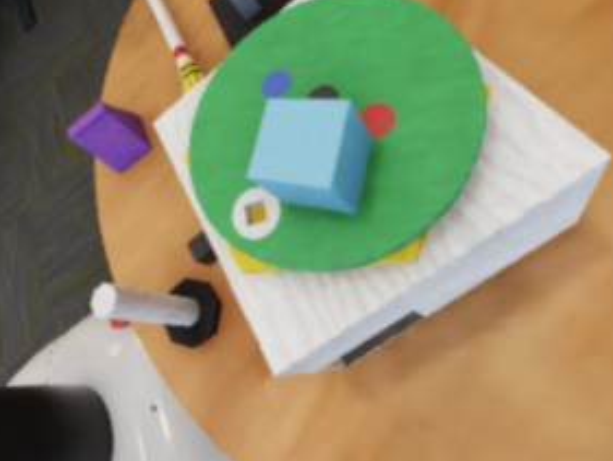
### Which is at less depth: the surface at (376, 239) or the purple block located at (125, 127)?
the surface at (376, 239)

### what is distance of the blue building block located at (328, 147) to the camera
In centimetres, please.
approximately 13.6cm

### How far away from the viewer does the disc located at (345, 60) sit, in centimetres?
approximately 17.5cm

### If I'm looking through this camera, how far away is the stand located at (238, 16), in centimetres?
approximately 31.1cm

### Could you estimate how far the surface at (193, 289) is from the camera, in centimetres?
approximately 28.1cm

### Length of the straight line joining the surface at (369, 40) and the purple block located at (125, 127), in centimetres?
approximately 20.9cm

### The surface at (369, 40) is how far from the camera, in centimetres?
approximately 17.3cm

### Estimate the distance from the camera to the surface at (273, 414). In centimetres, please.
approximately 25.5cm

